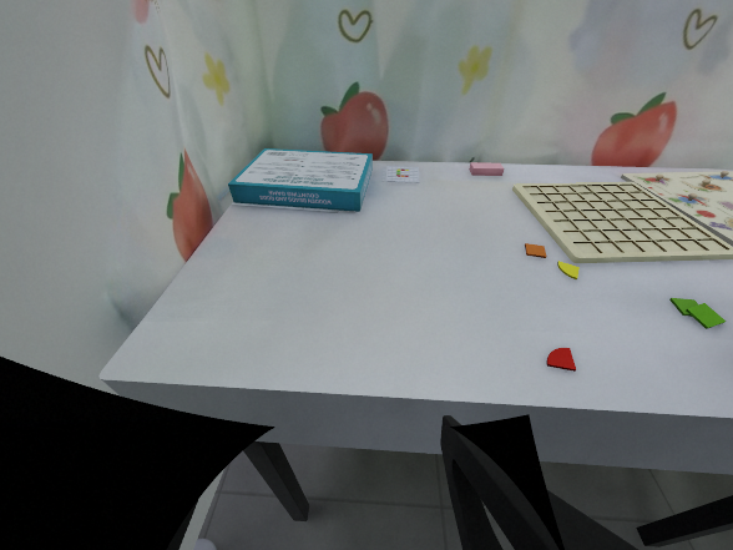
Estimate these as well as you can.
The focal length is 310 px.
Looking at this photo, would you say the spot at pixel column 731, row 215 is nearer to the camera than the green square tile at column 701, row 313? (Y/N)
N

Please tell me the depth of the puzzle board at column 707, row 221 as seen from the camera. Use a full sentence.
From the lens, the puzzle board at column 707, row 221 is about 47.6 cm away.

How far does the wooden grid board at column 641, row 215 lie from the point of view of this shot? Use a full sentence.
Looking through the camera, the wooden grid board at column 641, row 215 is about 48.5 cm away.

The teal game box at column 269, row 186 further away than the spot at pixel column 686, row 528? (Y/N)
N

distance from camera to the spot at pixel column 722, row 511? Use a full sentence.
By my estimate, the spot at pixel column 722, row 511 is 60.3 cm from the camera.

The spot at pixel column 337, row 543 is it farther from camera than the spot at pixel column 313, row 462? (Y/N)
N

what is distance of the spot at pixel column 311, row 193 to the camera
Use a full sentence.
The spot at pixel column 311, row 193 is at a depth of 49.8 cm.

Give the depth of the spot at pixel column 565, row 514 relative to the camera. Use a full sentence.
Measured from the camera, the spot at pixel column 565, row 514 is 6.4 cm away.

